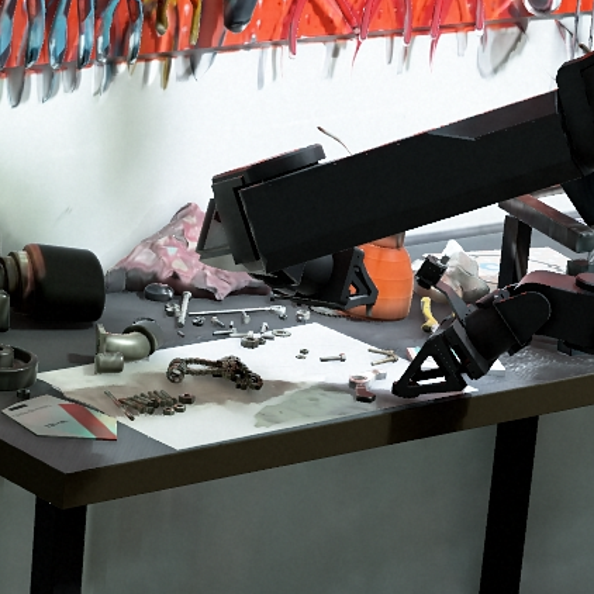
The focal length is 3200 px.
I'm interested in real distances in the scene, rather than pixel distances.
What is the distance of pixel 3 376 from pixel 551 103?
2.537 feet

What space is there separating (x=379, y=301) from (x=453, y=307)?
311mm

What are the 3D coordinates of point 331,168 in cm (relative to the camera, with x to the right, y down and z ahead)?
(3.3, -12.2, 303.0)

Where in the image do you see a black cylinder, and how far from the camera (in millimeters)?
(44,282), 3636 millimeters

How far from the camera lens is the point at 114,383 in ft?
11.485

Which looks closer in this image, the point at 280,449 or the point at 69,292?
the point at 280,449

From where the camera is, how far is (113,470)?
325.7cm

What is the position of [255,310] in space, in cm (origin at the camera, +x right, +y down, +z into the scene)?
(-4.9, 1.6, 379.6)

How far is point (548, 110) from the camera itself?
295.6 cm

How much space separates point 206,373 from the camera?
11.635ft

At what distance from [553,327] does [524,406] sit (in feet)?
0.641

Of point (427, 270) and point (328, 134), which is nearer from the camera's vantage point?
point (427, 270)

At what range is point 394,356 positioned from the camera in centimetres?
365.5

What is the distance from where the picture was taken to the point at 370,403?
3.510 m

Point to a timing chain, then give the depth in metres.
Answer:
(224, 372), 3.525 metres

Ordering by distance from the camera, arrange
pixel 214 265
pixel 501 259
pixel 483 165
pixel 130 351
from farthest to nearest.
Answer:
1. pixel 501 259
2. pixel 130 351
3. pixel 214 265
4. pixel 483 165

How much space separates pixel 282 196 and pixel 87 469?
384 mm

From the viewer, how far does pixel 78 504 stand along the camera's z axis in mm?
3239

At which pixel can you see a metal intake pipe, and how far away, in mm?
(149, 332), 3582 mm

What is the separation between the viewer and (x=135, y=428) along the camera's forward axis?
3.363 meters
